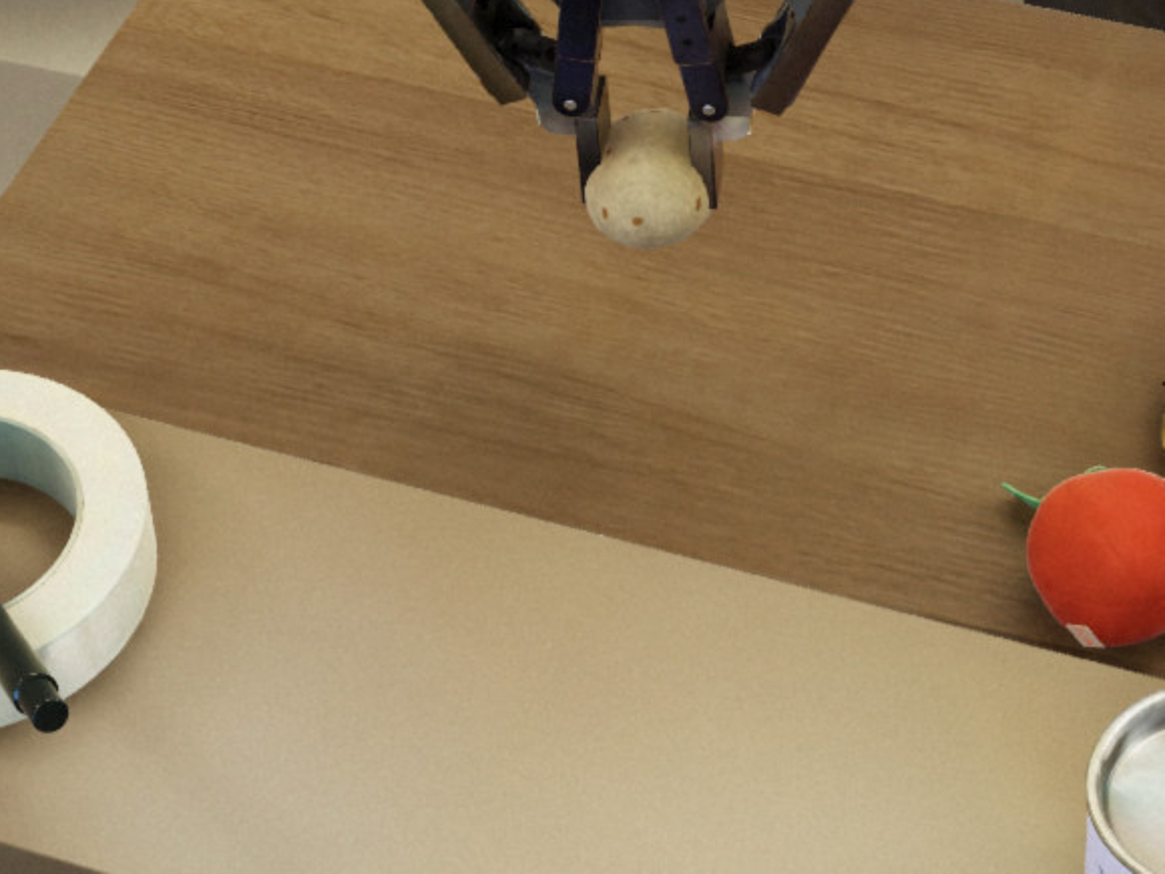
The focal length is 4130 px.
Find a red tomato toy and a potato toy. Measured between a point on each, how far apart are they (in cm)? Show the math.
Red tomato toy: at (1121, 537), depth ≈ 120.6 cm
Potato toy: at (629, 187), depth ≈ 126.1 cm
Offset in the image plane ≈ 17.5 cm
Depth offset = 126.1 - 120.6 = 5.5 cm
Distance = sqrt(offset in the image plane^2 + depth offset^2) = sqrt(17.5^2 + 5.5^2) = 18.3 cm
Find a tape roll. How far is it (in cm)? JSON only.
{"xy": [51, 457], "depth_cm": 112.4}
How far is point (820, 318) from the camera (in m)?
1.351
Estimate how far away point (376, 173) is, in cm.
142.0
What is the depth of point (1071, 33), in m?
1.443
